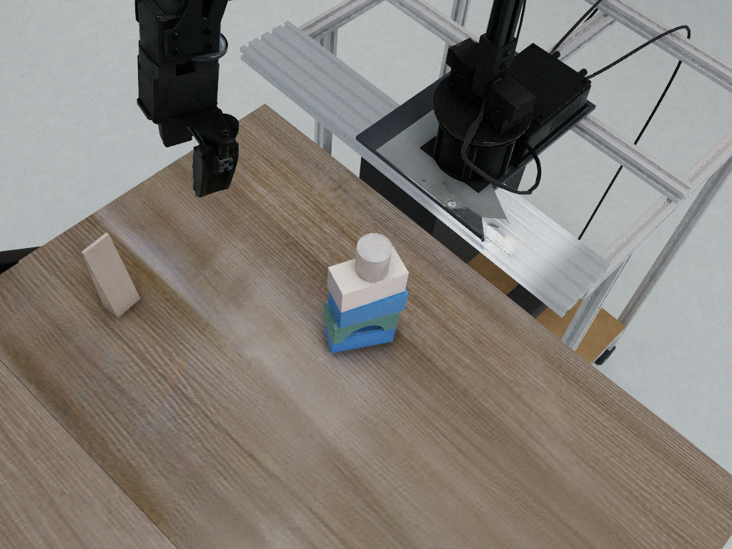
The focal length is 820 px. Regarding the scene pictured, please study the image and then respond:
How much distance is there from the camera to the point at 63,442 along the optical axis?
1.847 ft

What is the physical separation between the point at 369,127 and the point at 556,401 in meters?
0.372

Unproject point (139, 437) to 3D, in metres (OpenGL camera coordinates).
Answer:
(-0.195, -0.141, -0.706)

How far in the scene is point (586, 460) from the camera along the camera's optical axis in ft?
2.376

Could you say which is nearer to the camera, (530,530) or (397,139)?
(530,530)

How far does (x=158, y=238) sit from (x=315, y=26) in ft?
1.280

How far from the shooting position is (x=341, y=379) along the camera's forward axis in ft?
2.462

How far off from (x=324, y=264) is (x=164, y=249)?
16.0 centimetres

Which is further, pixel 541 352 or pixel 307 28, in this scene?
pixel 307 28

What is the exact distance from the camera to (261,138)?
35.68 inches

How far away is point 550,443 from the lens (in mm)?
730

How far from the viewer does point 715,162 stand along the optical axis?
96.8 centimetres

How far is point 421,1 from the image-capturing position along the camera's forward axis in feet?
3.483

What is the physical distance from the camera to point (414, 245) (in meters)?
0.840

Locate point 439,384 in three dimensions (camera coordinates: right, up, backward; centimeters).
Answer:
(6.8, -10.2, -75.5)

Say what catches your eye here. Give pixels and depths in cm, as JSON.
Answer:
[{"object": "natural wood cylinder", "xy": [374, 254], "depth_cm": 64.7}, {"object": "blue block", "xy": [369, 309], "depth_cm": 69.9}, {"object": "green block", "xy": [334, 334], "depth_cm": 71.7}, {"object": "natural wood wedge block", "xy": [105, 264], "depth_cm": 72.4}]

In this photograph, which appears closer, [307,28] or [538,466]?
[538,466]

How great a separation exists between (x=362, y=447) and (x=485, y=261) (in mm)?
844
